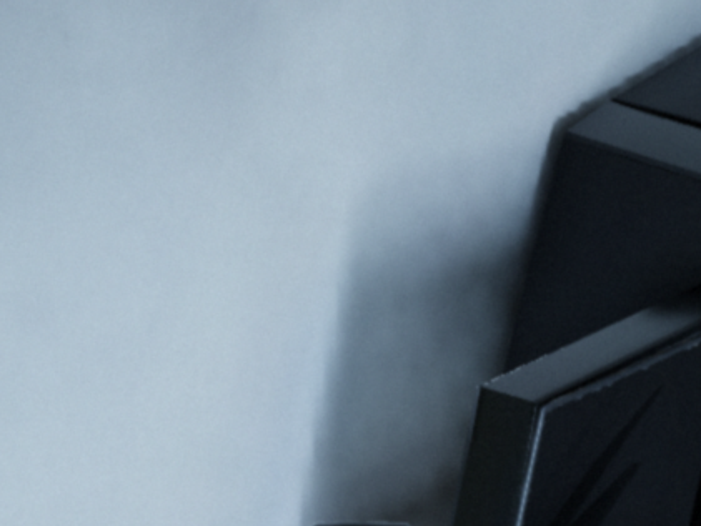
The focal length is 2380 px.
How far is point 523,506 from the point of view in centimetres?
28.3

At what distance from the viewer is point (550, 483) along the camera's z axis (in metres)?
0.29

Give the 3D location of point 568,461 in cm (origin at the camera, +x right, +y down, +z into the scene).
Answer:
(2.7, 2.4, 29.0)

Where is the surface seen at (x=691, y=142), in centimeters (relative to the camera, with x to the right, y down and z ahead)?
(4.9, -1.7, 34.5)

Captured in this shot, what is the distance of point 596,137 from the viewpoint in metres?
0.35

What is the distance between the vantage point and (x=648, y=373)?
0.992ft

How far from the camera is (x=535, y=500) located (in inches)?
11.25

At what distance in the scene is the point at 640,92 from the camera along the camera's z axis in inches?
14.23

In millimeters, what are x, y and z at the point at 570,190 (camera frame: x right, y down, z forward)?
(32, -11, 347)

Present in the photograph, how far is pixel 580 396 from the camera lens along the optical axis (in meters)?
0.29

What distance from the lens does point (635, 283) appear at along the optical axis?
342 mm

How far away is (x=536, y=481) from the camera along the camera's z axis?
28.5 centimetres
